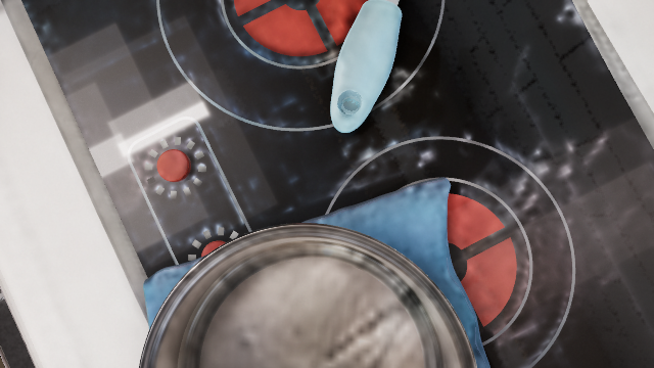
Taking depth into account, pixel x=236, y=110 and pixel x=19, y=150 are 84 millimeters apart.
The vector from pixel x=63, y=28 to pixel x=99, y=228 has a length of 77 millimeters.
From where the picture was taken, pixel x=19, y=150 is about 194 millimeters away.
